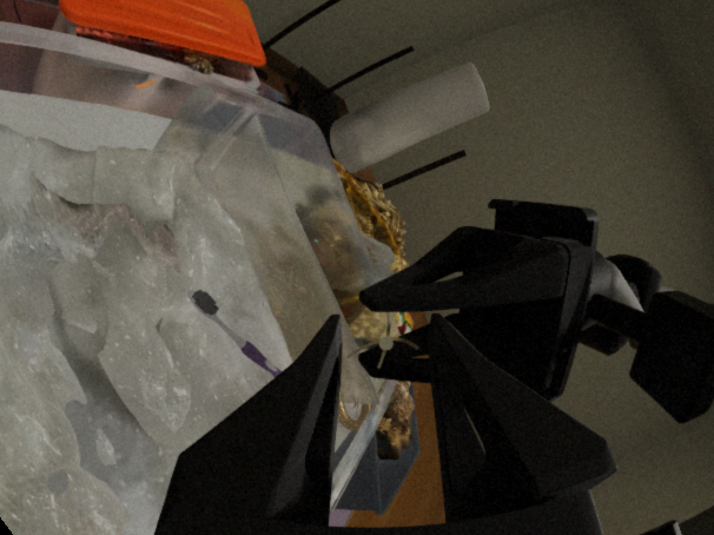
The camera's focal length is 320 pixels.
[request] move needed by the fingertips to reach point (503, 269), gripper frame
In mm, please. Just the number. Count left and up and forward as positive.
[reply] (-43, +20, +7)
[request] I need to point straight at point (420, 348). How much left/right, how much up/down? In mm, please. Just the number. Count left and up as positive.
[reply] (-17, -28)
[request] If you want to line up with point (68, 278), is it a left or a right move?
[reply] left
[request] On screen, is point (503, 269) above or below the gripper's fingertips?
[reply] above
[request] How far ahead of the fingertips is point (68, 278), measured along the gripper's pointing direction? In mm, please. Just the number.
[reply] 32
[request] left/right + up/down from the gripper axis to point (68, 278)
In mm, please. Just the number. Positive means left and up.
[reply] (+212, -10)
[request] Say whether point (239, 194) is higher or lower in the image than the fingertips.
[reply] higher
